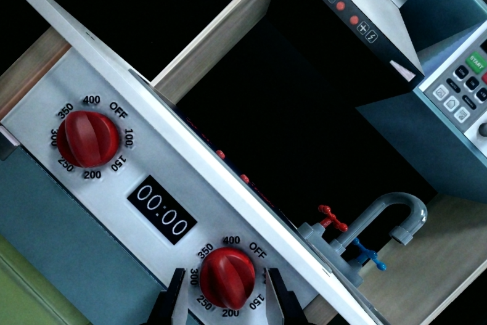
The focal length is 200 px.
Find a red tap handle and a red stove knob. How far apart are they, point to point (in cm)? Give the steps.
Red tap handle: pixel (324, 224), depth ≈ 34.2 cm
Red stove knob: pixel (226, 283), depth ≈ 12.9 cm
Offset across the image ≈ 17.2 cm
Depth offset = 34.2 − 12.9 = 21.3 cm
Total distance = √(offset across the image² + depth offset²) = √(17.2² + 21.3²) = 27.4 cm
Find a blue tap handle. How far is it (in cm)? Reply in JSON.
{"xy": [374, 256], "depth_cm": 32.1}
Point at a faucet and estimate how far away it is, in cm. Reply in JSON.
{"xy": [356, 227], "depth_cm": 34.1}
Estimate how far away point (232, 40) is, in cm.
36.3
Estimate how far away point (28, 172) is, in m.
0.145
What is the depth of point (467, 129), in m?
0.276
